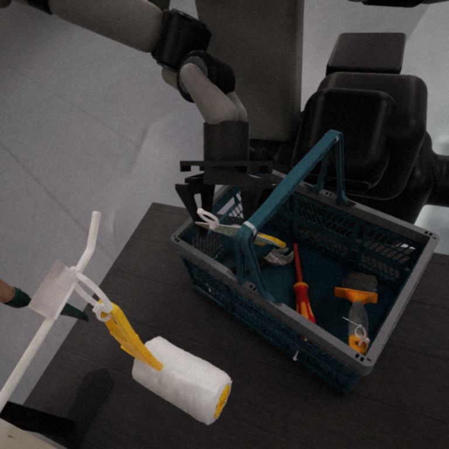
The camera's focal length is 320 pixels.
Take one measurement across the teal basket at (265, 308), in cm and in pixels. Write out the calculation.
Real size ≈ 25.6 cm
Opposite edges: (246, 327), (370, 208)
Size in pixels = √((370 − 246)² + (327 − 208)²) = 172 px
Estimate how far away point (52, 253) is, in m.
1.84
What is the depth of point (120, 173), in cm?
220.6
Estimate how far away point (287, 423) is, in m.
0.43
